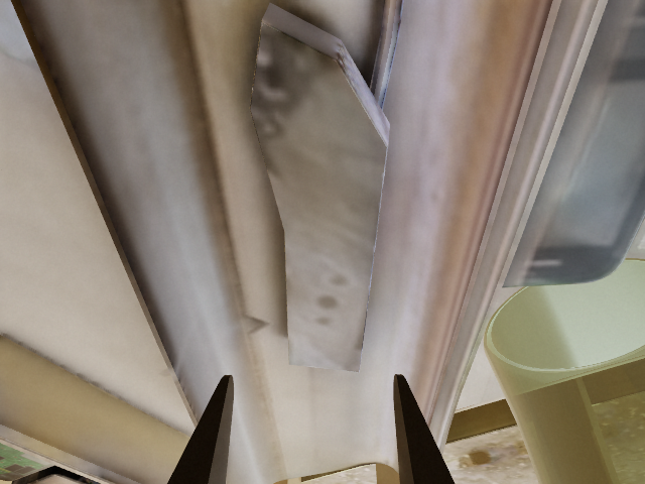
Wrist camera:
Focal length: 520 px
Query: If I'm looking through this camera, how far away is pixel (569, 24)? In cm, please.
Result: About 9.3 cm.
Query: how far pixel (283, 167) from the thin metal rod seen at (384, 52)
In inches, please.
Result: approx 1.2 in
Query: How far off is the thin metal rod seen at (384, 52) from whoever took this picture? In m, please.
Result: Depth: 0.100 m.
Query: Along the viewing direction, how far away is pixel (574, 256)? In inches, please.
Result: Roughly 6.2 in.
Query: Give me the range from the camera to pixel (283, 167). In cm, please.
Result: I'd estimate 11.0 cm.
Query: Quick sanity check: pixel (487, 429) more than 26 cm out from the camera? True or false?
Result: true
